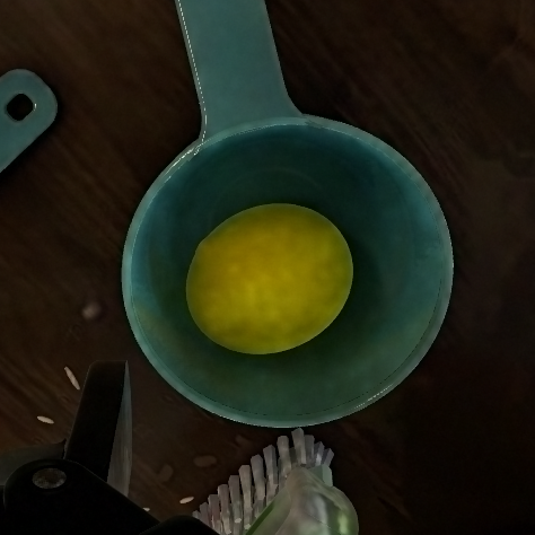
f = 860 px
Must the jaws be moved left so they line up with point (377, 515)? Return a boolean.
False
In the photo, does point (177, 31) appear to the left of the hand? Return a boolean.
True
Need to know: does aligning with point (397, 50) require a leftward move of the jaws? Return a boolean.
False
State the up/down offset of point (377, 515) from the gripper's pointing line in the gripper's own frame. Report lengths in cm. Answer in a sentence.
The TCP, moving up or down in the tool frame to center on point (377, 515), needs to go 12.2 cm down.
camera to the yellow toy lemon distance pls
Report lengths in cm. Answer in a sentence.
The photo places the yellow toy lemon at a depth of 24.8 cm.
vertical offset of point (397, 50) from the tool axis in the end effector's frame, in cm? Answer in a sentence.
In the eye-in-hand camera, the up/down gap between the gripper's aim and point (397, 50) is 5.1 cm up.
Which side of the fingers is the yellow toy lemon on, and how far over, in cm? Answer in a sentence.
In the left-right direction, the yellow toy lemon is displaced from the claw by 0.5 cm to the left.
